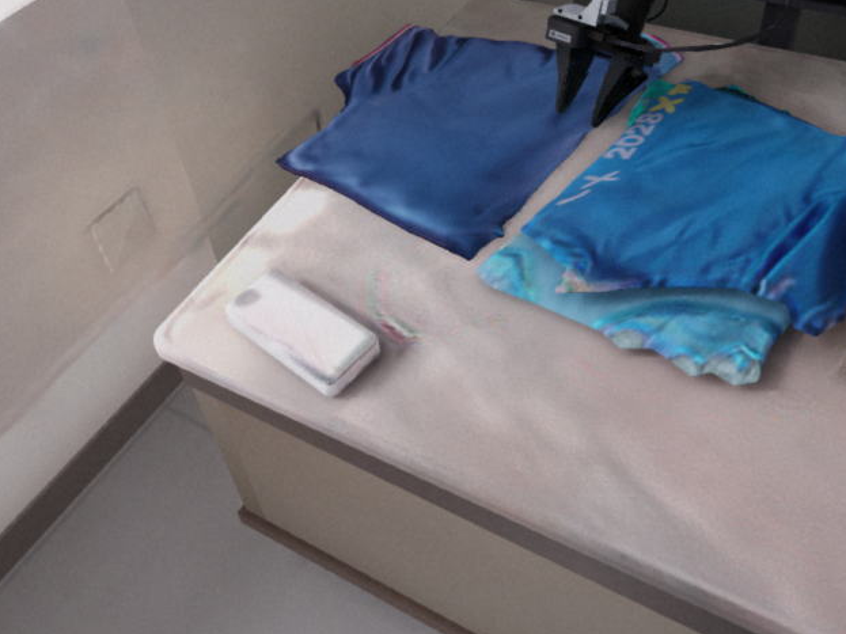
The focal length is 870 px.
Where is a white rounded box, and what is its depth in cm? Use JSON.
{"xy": [330, 348], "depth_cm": 77.4}
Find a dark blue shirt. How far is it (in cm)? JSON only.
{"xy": [501, 135], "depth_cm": 99.8}
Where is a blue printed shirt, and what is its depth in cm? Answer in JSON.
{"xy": [724, 219], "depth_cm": 82.3}
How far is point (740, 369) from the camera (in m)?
0.721
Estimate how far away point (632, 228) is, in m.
0.827
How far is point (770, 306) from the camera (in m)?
0.766
